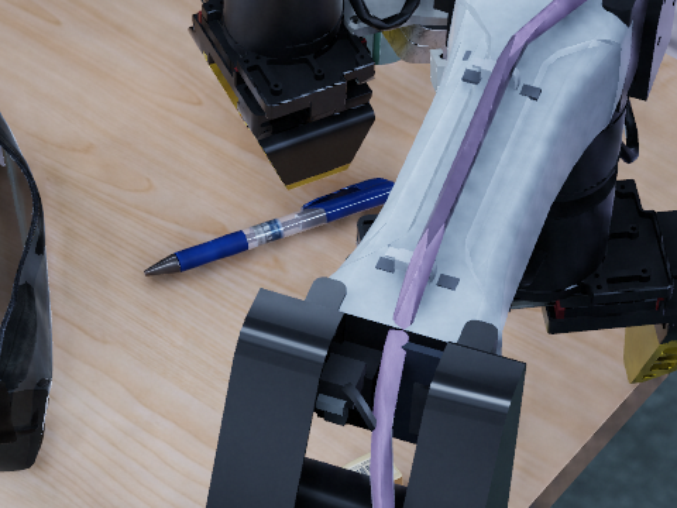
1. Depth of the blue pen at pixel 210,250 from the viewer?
It's about 1.61 m away.
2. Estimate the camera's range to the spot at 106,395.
It's 1.56 m away.
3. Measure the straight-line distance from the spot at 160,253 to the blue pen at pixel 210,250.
0.03 m or so.
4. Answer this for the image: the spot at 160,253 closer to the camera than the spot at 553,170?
no
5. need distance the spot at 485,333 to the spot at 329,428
About 0.55 m apart.
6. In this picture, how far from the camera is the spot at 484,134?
I'd say 1.05 m.
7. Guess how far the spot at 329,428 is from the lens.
I'd say 1.55 m.
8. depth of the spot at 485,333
The depth is 1.00 m.
